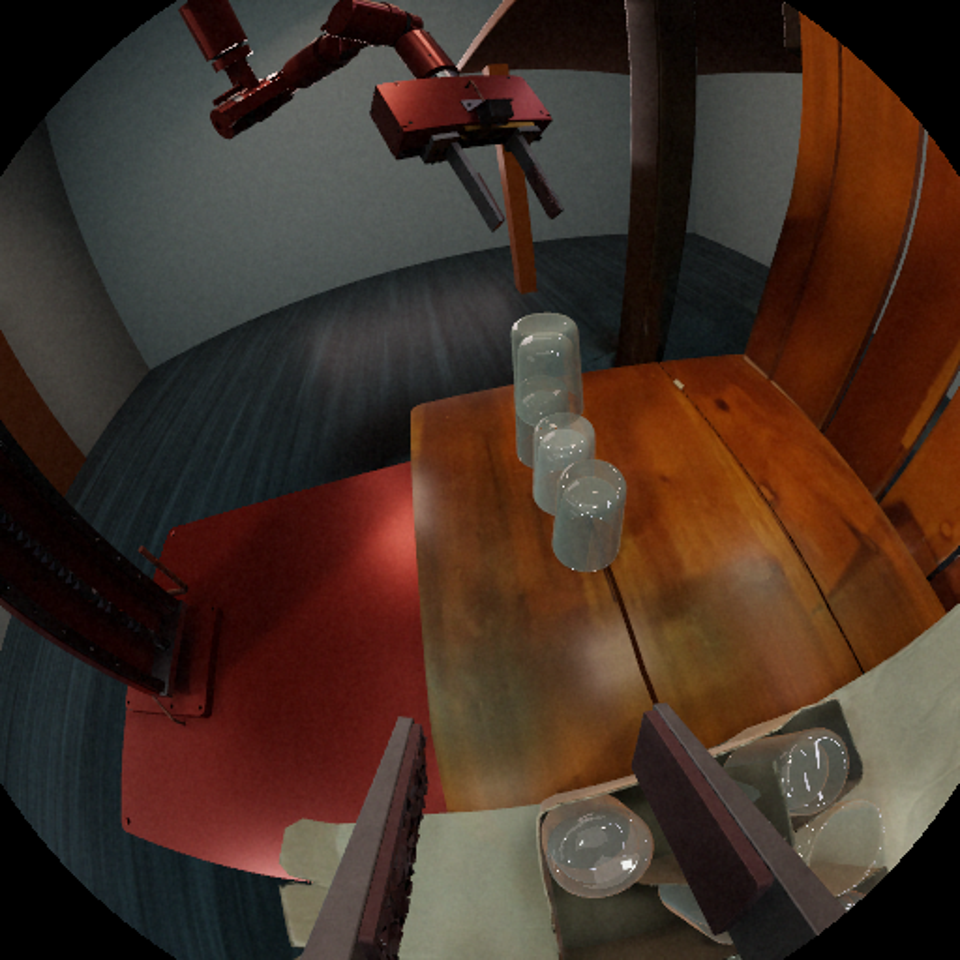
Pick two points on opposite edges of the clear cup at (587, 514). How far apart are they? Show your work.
Physical size ≈ 4.3 cm
Endpoints: (555, 512), (624, 518)
Size in the image = √((624 - 555)² + (518 - 512)²) = 69 px
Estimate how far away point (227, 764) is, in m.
0.31
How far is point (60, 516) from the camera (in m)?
0.25
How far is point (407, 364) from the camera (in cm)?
136.5
